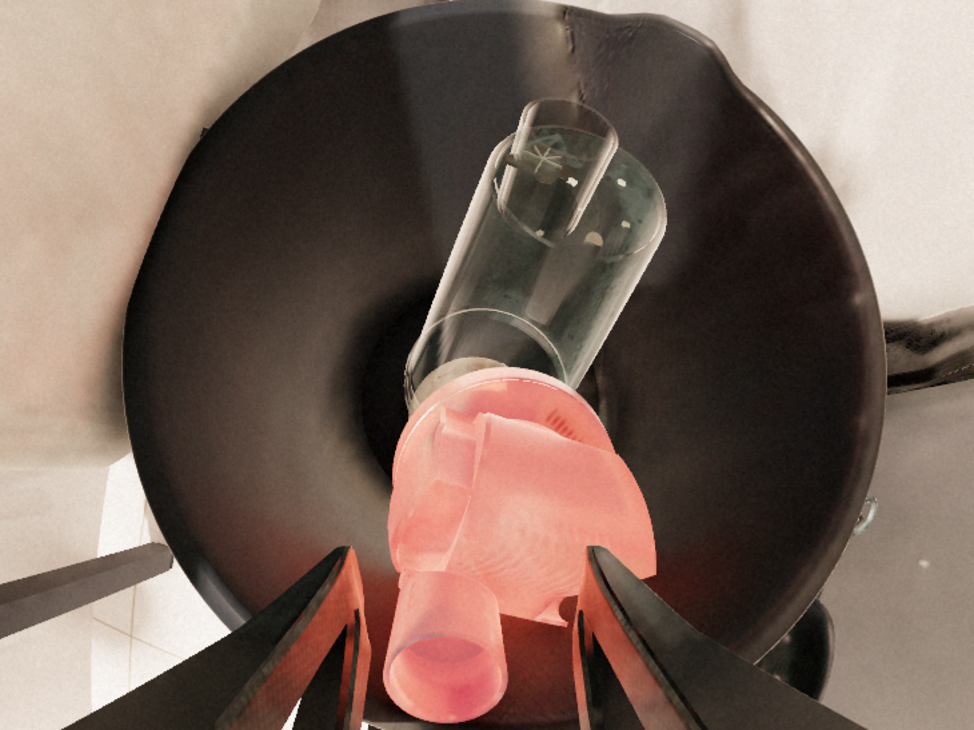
**Which way, up or down in its own camera frame, should the end effector shift to point directly at the surface at (754,307)?**
Up in the wrist-cam view.

**In the wrist camera image, what side-to-side and up-down translation aligns the tool tip with the surface at (59,461), in centimetres?**
The offset is 12.6 centimetres to the left and 0.3 centimetres up.

**Determine the left-right offset of the surface at (754,307) from the fingertips. I need it in centimetres.**
From here, 12.9 centimetres to the right.

**Estimate the left/right move needed to align the gripper with the surface at (697,391). I need it in centimetres.**
From here, 12.0 centimetres to the right.

**What depth would a depth sensor at the camera report for the surface at (59,461), in centimetres?**
Maybe 11.6 centimetres.

